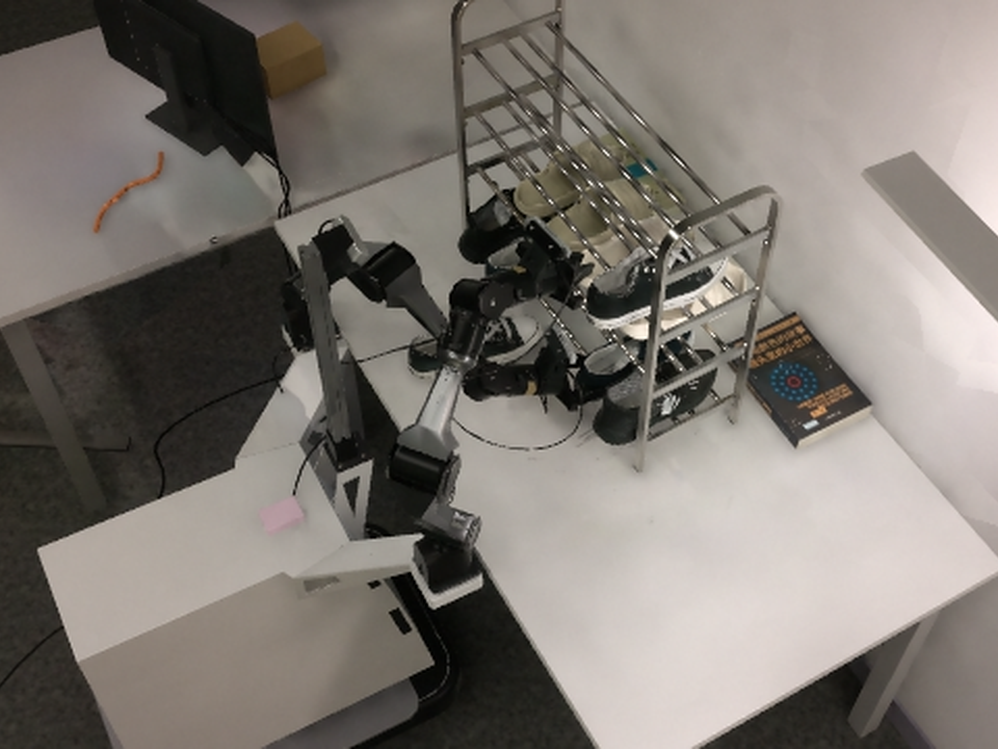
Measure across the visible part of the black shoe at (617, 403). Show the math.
Physical span ≈ 12.0 cm
Edge pixels: (613, 445), (620, 378)
Span in the image = sqrt((620 - 613)^2 + (445 - 378)^2) = 67 px
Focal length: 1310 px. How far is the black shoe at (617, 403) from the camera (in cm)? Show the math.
Distance = focal length * physical span / span in the image = 1310 * 12.0 / 67 = 234.6 cm
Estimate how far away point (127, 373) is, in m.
3.456
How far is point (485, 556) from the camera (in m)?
2.297
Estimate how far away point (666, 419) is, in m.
2.492
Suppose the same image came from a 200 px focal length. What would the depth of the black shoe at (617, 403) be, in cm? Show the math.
Distance = focal length * physical span / span in the image = 200 * 12.0 / 67 = 35.8 cm
